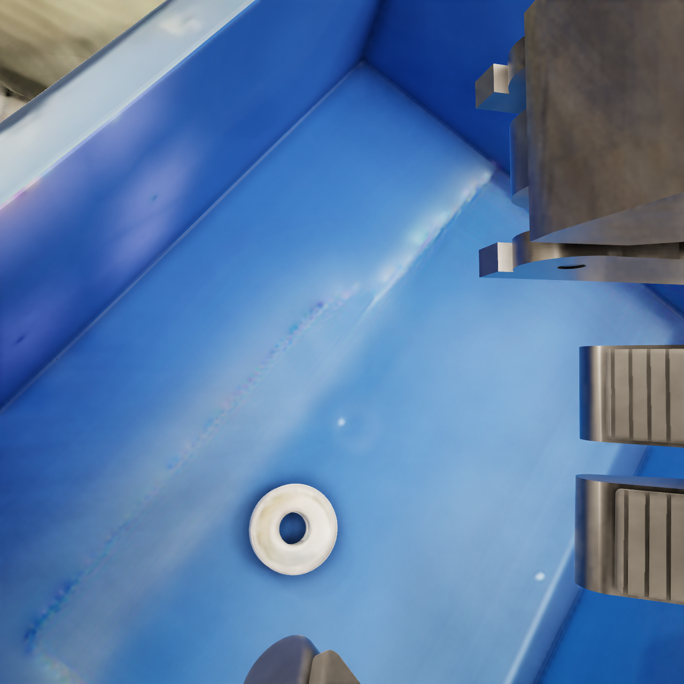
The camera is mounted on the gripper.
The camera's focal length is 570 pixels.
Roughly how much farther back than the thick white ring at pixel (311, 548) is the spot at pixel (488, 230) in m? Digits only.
0.086
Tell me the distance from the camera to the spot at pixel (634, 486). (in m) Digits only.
0.117
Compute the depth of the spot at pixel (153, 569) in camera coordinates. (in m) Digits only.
0.237
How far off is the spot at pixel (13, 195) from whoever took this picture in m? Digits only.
0.157
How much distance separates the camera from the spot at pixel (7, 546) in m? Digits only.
0.228
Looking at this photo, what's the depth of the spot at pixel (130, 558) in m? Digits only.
0.236
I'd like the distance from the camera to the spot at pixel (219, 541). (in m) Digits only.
0.246
